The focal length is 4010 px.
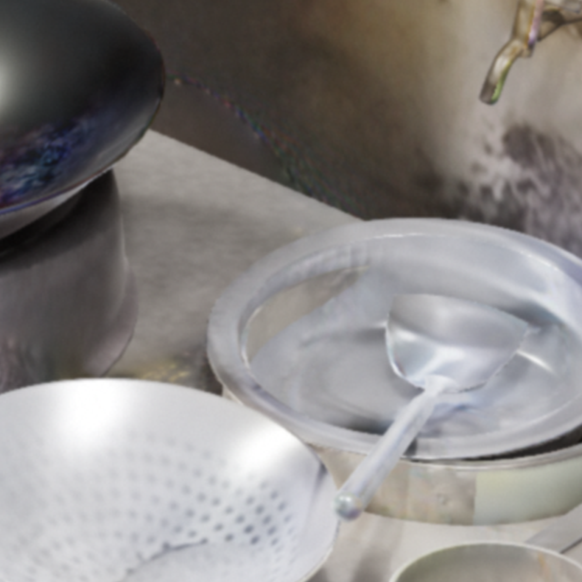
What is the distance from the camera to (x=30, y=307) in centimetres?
276.8

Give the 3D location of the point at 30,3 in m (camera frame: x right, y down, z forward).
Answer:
(-0.194, -0.213, 2.983)

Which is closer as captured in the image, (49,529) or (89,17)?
(49,529)

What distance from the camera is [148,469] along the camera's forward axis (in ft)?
8.636

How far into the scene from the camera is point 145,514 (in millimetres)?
2619

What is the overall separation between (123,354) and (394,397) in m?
0.196

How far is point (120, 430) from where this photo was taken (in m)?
2.640

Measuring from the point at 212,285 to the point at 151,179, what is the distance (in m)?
0.174

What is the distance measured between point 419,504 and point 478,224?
0.313m

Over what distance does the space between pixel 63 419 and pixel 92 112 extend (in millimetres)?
335

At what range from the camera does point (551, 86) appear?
290.8cm

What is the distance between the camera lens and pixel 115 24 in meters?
2.925

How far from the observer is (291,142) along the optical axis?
309.2cm

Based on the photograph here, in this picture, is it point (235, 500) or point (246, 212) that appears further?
point (246, 212)

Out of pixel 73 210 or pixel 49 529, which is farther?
pixel 73 210

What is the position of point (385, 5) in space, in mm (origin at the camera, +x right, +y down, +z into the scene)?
(70, -212, 2982)

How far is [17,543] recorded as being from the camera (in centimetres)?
258.3

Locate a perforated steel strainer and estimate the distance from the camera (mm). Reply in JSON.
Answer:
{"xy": [7, 514], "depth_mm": 2594}
